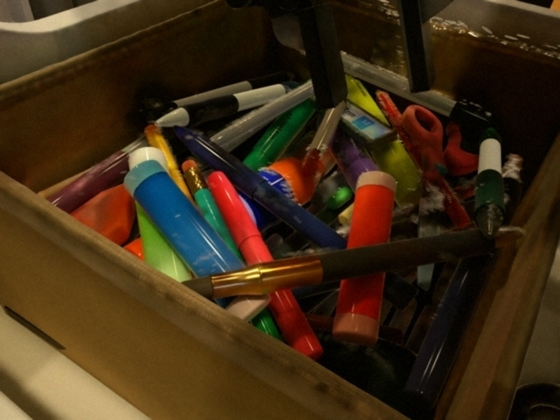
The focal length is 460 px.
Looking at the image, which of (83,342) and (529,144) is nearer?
(83,342)

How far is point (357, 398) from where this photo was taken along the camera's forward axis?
3.83 inches

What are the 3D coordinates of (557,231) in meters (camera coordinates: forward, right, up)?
(0.142, 0.086, -0.007)

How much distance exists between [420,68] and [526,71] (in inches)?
5.06

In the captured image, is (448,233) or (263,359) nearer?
(263,359)

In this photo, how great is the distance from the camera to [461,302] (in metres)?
0.167

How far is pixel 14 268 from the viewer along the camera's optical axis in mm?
178

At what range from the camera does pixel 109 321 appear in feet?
0.488

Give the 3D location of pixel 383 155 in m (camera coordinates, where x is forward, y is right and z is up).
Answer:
(0.251, 0.057, 0.030)

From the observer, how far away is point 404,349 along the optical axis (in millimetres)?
170

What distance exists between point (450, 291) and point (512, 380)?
71 millimetres

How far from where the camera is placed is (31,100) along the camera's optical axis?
0.191 metres

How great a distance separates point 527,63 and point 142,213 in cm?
21.8

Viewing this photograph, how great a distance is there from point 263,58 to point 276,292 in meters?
0.206

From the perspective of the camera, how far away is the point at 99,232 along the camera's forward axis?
0.580 feet

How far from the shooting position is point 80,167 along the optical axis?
22.5 cm

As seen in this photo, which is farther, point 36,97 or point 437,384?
point 36,97
